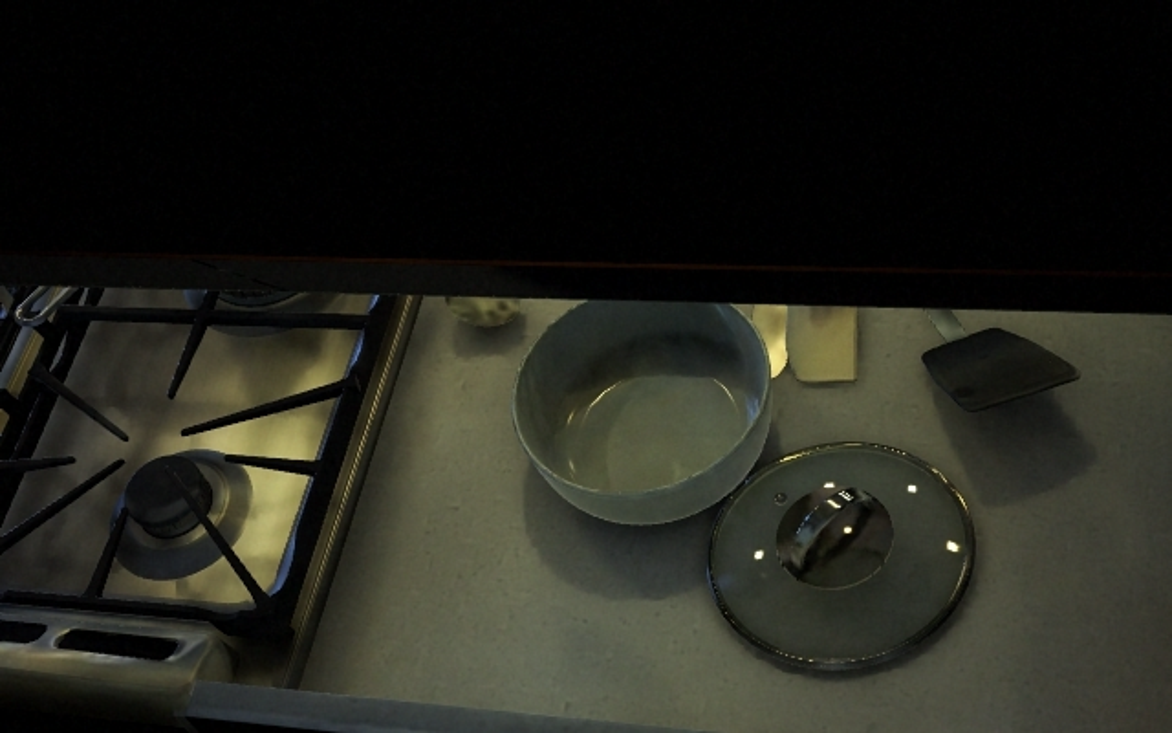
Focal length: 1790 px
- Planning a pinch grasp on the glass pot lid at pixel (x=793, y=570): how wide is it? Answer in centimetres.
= 17
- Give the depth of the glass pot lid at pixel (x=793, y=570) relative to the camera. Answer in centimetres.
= 115
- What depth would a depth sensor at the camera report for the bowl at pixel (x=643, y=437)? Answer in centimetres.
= 127
